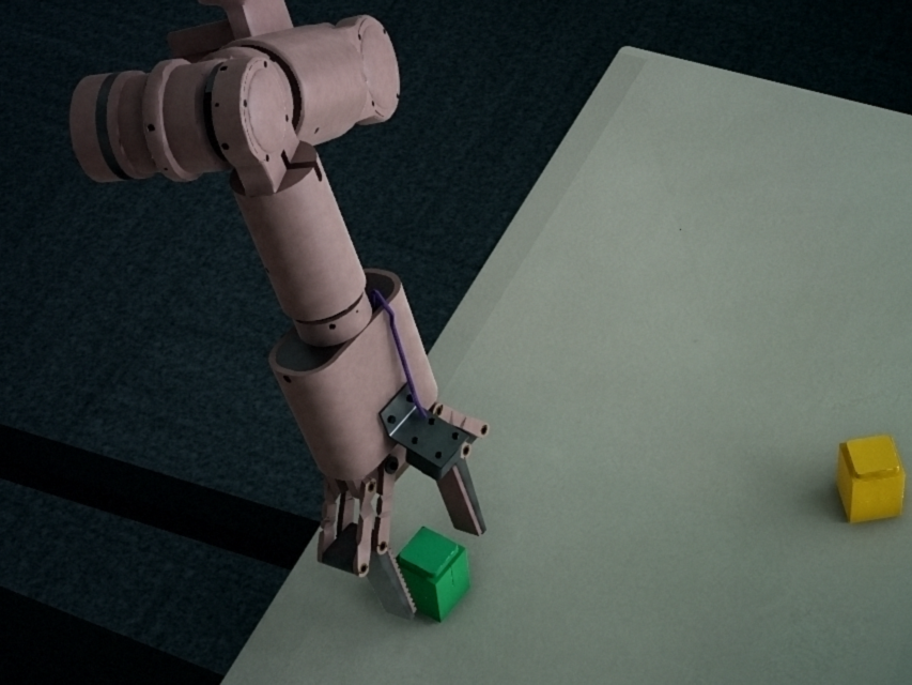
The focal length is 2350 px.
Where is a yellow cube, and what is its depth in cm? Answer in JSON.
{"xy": [869, 466], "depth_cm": 139.2}
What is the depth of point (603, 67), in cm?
290.0
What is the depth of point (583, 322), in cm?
155.1
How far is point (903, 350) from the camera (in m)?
1.506
